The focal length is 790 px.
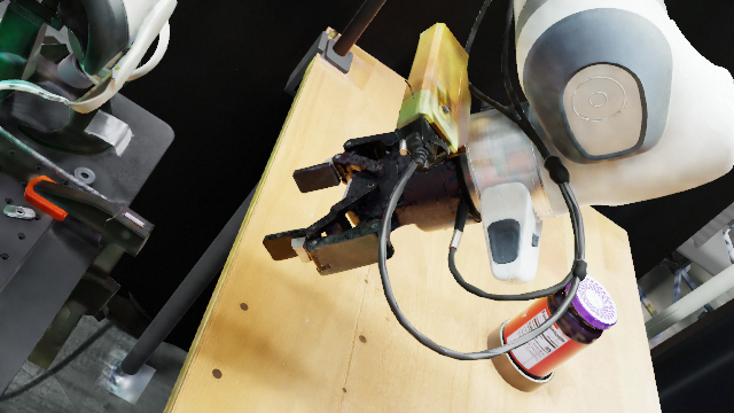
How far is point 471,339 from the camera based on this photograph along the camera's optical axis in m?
0.884

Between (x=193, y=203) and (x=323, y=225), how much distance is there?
88.8 cm

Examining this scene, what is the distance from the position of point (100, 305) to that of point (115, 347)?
0.960 meters

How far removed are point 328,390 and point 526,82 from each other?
363 millimetres

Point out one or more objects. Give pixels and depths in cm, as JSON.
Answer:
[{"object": "tape roll", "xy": [512, 374], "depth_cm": 86.1}]

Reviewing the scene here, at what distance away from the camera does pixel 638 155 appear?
51.4 centimetres

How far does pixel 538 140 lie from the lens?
52.5 centimetres

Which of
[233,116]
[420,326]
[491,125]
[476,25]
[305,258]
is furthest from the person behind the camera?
[233,116]

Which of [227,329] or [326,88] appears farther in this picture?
[326,88]

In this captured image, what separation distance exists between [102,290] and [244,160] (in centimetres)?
66.2

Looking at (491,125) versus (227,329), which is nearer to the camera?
(491,125)

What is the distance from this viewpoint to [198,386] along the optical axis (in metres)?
0.640

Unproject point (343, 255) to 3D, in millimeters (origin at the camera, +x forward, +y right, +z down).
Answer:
(569, -17, 35)

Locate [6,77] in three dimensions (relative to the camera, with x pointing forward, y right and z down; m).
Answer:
(0.730, -0.335, -0.120)

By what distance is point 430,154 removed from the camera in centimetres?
48.6

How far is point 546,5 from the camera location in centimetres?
47.6

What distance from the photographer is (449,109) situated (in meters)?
0.523

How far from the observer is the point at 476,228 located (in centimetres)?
103.6
